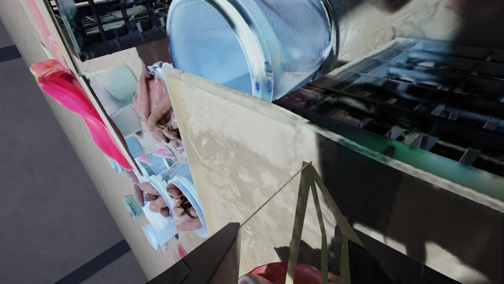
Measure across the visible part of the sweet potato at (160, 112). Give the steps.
Physical span ≈ 4.0 cm
Edges: (155, 108), (169, 121)
Span in the image = √((169 - 155)² + (121 - 108)²) = 19 px
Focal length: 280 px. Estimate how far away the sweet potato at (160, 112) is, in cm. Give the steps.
Distance from the camera = focal length × physical span / span in the image = 280 × 4.0 / 19 = 58.9 cm
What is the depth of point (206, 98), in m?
0.215
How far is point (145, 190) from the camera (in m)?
1.101
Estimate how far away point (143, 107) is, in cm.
57.6
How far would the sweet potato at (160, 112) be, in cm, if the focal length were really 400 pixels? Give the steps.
Distance from the camera = focal length × physical span / span in the image = 400 × 4.0 / 19 = 84.2 cm
